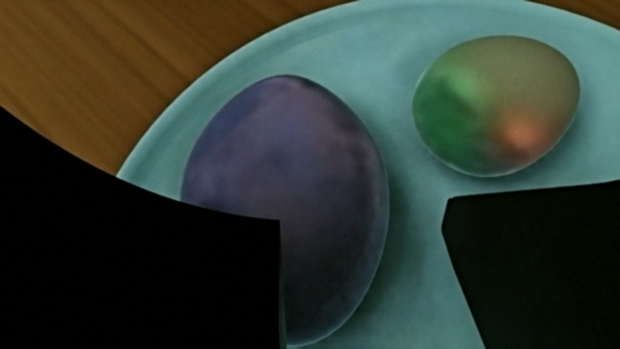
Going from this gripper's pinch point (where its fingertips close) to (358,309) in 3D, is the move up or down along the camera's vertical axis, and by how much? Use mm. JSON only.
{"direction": "down", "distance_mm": 37}

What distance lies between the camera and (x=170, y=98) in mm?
205

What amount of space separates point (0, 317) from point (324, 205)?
0.348ft

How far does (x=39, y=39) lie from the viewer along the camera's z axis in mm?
224

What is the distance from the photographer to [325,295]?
12.5 cm

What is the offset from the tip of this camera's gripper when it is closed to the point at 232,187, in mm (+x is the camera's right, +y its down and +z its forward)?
(-22, -7, 4)

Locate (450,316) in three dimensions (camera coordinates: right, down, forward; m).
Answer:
(0.048, 0.049, 0.157)

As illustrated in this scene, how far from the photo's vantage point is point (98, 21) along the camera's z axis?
225 mm

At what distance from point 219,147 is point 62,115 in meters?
0.111

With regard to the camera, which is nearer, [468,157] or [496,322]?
[496,322]

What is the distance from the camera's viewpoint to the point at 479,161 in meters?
0.149

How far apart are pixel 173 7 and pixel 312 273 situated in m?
0.162

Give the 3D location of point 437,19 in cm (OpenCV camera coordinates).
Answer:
(5.2, -6.4, 18.9)

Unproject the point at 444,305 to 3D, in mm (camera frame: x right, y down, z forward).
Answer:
(47, 45, 159)

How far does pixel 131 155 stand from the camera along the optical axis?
17.0 cm

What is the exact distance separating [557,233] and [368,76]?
0.133 m

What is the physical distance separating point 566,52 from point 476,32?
3.5cm

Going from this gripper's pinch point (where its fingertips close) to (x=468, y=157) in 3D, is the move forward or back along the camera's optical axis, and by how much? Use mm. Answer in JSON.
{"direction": "forward", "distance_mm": 25}

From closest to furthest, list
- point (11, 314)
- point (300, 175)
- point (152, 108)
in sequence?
point (11, 314), point (300, 175), point (152, 108)

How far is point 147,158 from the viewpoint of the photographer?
17.3 centimetres

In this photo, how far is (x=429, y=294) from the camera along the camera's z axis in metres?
0.161

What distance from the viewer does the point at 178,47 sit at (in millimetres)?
215

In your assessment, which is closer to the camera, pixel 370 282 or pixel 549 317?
pixel 549 317

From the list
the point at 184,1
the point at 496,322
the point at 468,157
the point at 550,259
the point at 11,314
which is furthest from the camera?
the point at 184,1

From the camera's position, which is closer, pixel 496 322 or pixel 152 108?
pixel 496 322

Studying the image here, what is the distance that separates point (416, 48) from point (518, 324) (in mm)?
135

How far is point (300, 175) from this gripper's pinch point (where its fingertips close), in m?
0.011
